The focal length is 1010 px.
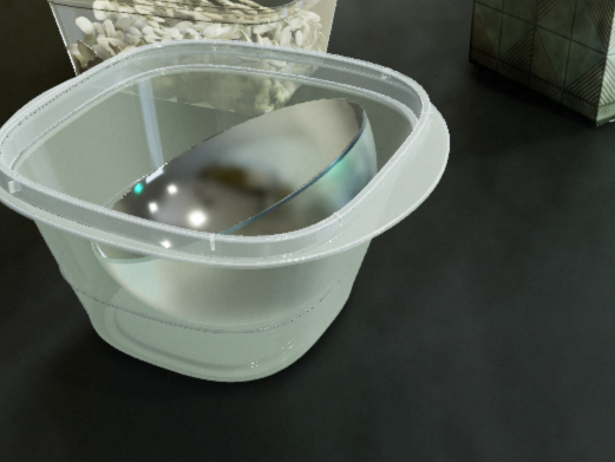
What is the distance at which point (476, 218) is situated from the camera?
1.654 feet

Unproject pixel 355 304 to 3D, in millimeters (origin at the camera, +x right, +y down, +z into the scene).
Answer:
(20, 32, 445)

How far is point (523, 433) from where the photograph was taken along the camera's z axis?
37.9cm

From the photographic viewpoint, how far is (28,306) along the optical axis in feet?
1.449

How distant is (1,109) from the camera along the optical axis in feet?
2.014

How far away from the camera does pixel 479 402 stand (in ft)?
1.288

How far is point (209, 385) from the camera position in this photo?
398 millimetres

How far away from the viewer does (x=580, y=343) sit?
0.423 m

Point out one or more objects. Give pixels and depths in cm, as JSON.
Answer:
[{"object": "translucent plastic bowl", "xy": [148, 278], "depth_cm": 35.9}]

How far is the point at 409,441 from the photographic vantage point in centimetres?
37.4
